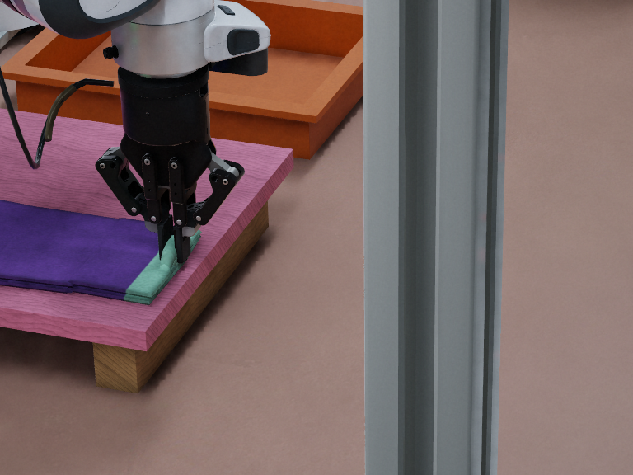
[request] Pick the farther one: the surface at 280,112 or the board near 150,336.
[reply] Looks like the surface at 280,112.
[request] Report the depth value at the surface at 122,176.
[reply] Close to 220 cm.
[request] The surface at 271,323 — depth?
[reply] Around 228 cm.
[request] What is the depth value of the surface at 280,179?
[reply] Its depth is about 240 cm.
[request] How far is the surface at 280,112 from the board near 150,336?
[reply] roughly 47 cm
[request] Where along the depth axis is the surface at 588,226, counting from the camera?
[reply] About 243 cm from the camera.
[request] How much distance separates the camera from the surface at 11,345?
[reply] The surface at 11,345 sits about 226 cm away.
[request] What distance is the surface at 8,155 from the camera at?
[reply] It's about 242 cm away.
